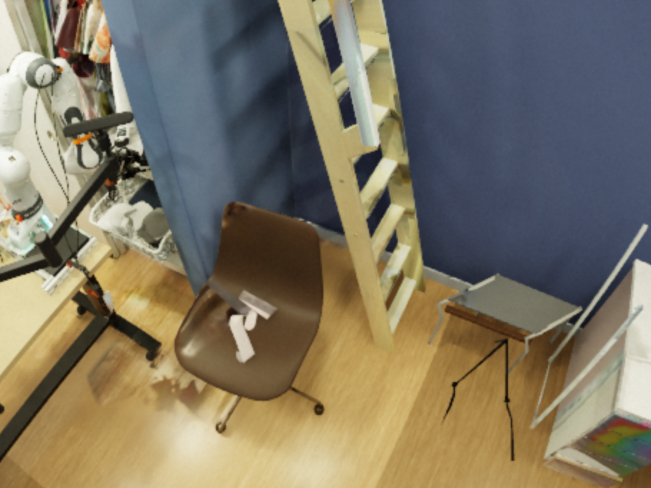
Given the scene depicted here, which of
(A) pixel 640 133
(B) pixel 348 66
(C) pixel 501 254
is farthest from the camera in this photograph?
(C) pixel 501 254

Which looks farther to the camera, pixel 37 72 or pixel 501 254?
pixel 501 254

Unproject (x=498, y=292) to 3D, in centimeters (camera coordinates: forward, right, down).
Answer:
(212.3, 76.7, 21.4)

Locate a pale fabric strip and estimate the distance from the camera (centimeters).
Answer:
[263,306], 201.5 centimeters

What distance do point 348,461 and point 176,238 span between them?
1.207 m

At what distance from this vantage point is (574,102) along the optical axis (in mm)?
1561

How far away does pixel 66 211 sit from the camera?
104.5cm

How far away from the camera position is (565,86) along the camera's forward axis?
1.536 meters

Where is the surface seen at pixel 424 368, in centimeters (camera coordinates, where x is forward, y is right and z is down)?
(233.5, 47.7, 59.9)

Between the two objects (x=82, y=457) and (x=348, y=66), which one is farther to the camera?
(x=82, y=457)

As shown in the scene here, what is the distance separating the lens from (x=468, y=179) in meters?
2.056

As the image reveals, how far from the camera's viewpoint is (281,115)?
218.4cm

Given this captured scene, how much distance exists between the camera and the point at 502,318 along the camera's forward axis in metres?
2.073

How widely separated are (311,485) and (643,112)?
1.961m

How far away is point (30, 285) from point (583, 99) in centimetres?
206.9

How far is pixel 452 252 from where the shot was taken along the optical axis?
7.989 ft

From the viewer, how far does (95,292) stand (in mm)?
1668

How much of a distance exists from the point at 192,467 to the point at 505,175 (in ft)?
6.030

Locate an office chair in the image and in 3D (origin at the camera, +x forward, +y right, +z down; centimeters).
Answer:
(248,256), at (199.2, -31.0, 5.1)
